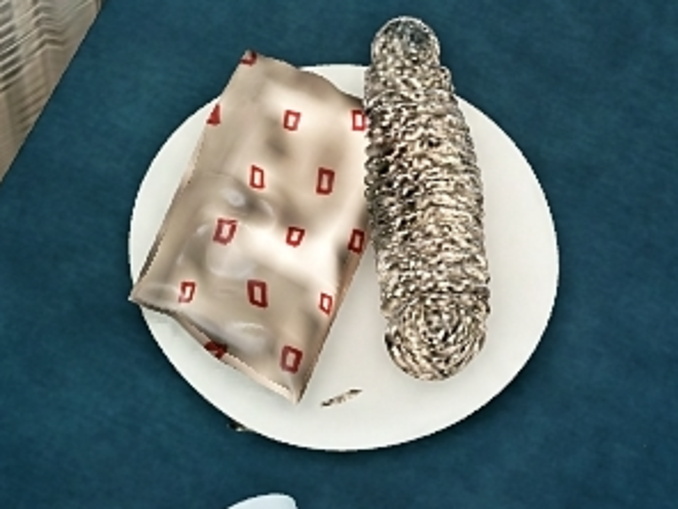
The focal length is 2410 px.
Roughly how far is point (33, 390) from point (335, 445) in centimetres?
14.6

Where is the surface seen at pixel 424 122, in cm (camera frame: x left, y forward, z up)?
(-4.1, 115.9, 6.3)

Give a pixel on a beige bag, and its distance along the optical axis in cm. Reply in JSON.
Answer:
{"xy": [276, 186], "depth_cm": 114.9}

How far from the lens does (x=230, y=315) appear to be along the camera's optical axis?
1.120 m

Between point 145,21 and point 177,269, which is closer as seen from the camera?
point 177,269

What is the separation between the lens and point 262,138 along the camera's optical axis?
3.787ft

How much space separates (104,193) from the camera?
118.7 cm

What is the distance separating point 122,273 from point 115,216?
32mm

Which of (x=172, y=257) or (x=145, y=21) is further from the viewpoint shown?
(x=145, y=21)

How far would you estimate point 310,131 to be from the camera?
3.807 ft

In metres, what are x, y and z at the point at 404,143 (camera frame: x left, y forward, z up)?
(-0.031, 1.155, 0.053)

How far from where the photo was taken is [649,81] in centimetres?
122.8

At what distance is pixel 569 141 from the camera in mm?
1210

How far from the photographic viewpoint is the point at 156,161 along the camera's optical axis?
3.867 ft

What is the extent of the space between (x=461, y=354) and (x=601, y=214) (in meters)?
0.118

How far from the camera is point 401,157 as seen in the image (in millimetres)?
1154

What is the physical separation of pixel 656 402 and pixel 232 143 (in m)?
0.237
